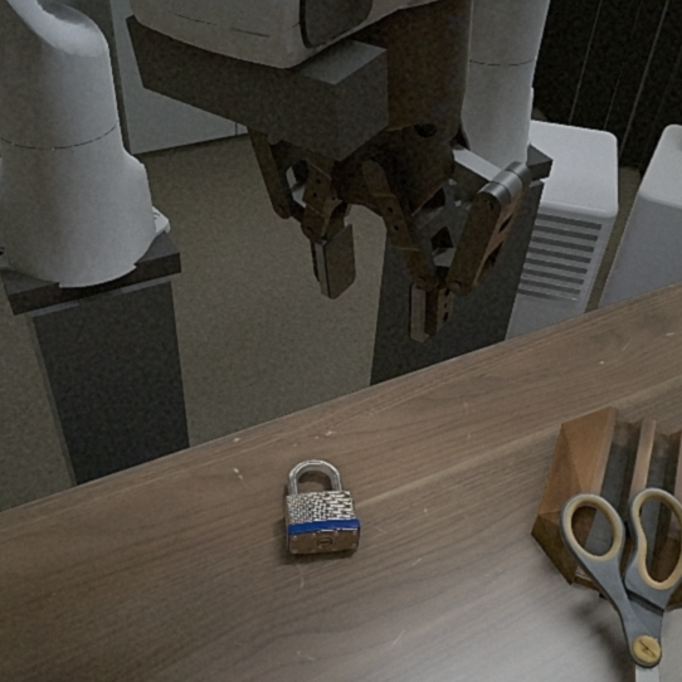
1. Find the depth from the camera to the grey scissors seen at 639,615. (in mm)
497mm
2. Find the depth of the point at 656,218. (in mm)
1652mm
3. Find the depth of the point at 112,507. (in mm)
577mm
